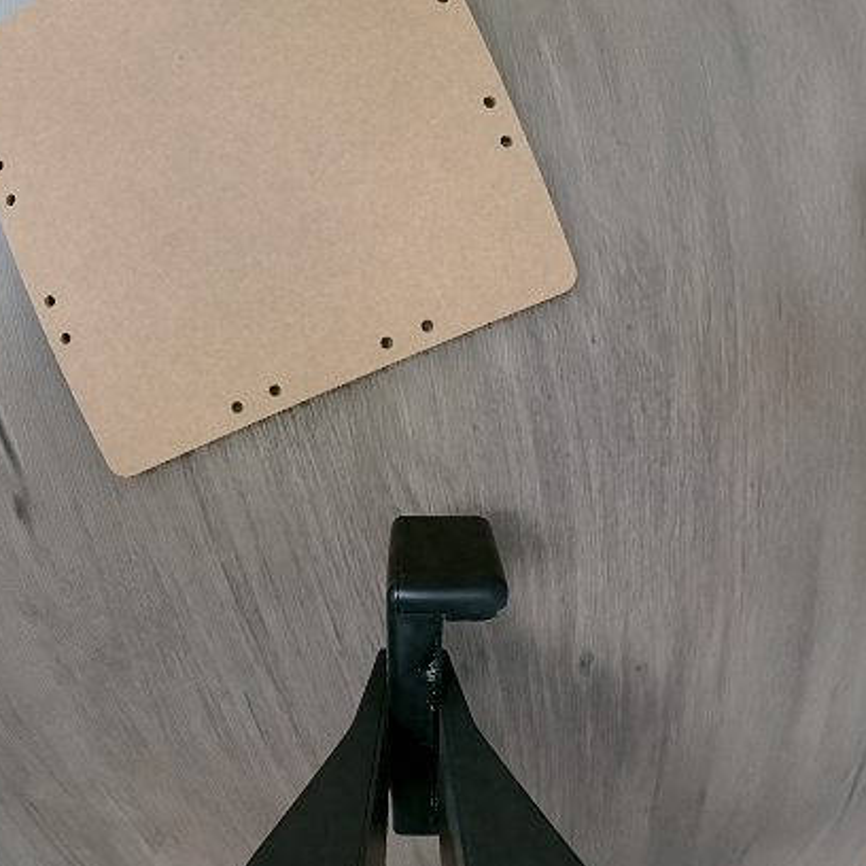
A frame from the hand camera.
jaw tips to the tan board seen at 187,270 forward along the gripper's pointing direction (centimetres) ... 4
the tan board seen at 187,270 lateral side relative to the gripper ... left
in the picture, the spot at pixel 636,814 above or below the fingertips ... below
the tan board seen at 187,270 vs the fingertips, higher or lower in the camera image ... higher
